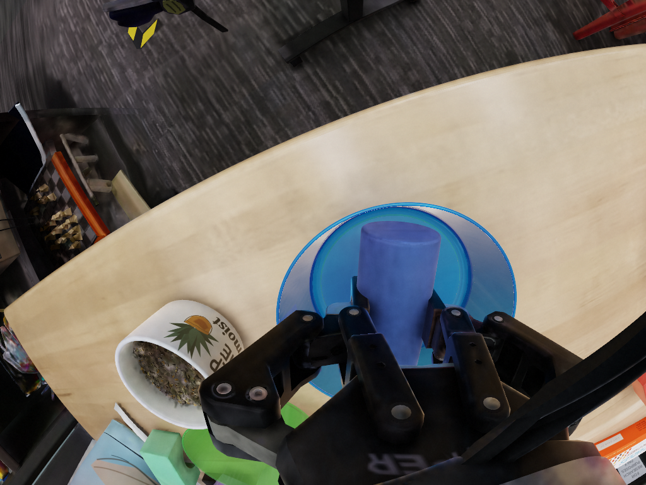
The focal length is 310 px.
**Of the white round container at pixel column 207, row 336 and the stool at pixel column 579, row 33, which one is farther from the camera?**
the stool

**Of the surface at column 205, row 76 and the surface at column 339, row 199, which one is farther from the camera?**
the surface at column 205, row 76

**Of the surface at column 85, row 446 and the surface at column 191, row 264, which one is farther from the camera?**
the surface at column 85, row 446

**Of the surface at column 259, row 117 and the surface at column 195, row 211, which one is farther from the camera?**
the surface at column 259, row 117

**How far is the white round container at pixel column 207, row 336 to the stool at pixel column 579, row 33?**
roughly 1544 mm

